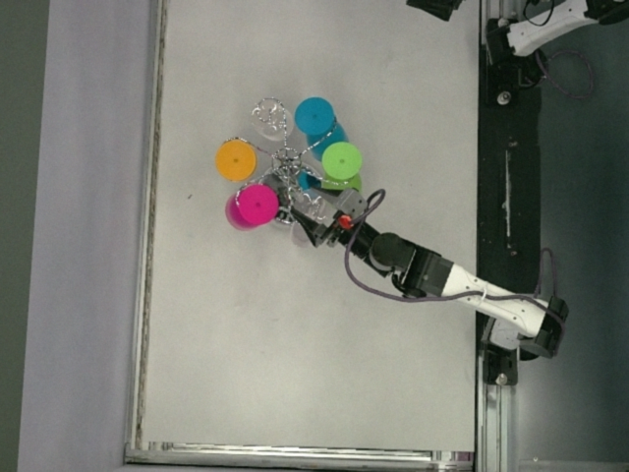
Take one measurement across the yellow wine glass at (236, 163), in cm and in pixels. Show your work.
True size ≈ 7.7 cm
Edges: (236, 140), (236, 181)
Apparent size = 181 − 140 = 41 px
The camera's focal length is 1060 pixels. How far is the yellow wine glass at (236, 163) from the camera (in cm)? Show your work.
Distance = focal length × true size ÷ apparent size = 1060 × 7.7 ÷ 41 = 199.1 cm
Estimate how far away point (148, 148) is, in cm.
235.6
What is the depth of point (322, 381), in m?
2.265
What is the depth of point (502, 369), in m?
2.241
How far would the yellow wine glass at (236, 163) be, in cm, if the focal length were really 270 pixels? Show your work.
Distance = focal length × true size ÷ apparent size = 270 × 7.7 ÷ 41 = 50.7 cm
